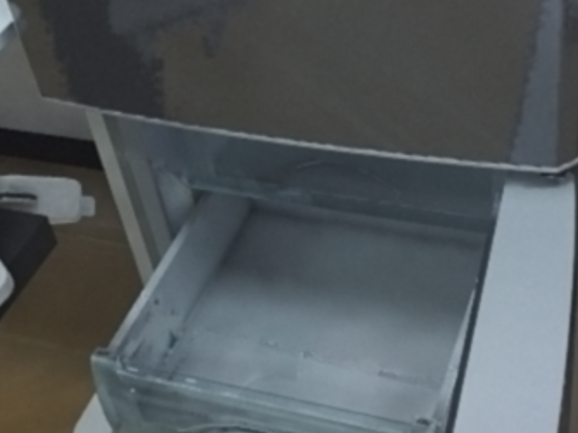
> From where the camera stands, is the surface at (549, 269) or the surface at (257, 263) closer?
I'd say the surface at (549, 269).
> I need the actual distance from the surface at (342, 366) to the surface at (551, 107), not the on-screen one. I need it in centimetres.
About 45.5 cm.
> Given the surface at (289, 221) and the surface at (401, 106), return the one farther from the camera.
The more distant is the surface at (289, 221).
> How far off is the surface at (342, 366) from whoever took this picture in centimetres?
Roughly 119.1 cm.
